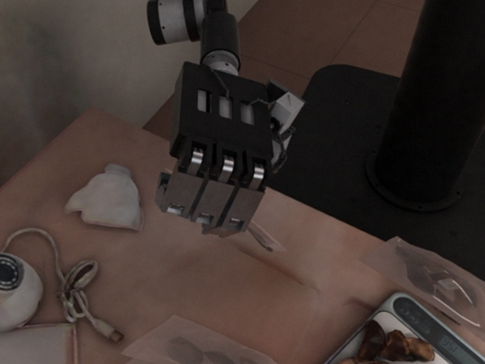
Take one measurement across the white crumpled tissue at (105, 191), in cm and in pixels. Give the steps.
Actual size ≈ 9.3 cm
Opposite edges: (101, 224), (109, 163)
Size in the image = √((109 - 101)² + (224 - 163)²) = 62 px
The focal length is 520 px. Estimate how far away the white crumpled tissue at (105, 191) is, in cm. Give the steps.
Distance from the camera = focal length × actual size / size in the image = 520 × 9.3 / 62 = 78.0 cm
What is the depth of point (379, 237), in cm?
96.4
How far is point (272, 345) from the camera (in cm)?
62.4
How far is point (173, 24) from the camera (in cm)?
70.4
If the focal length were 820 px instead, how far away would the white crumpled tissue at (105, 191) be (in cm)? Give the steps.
Distance from the camera = focal length × actual size / size in the image = 820 × 9.3 / 62 = 123.0 cm
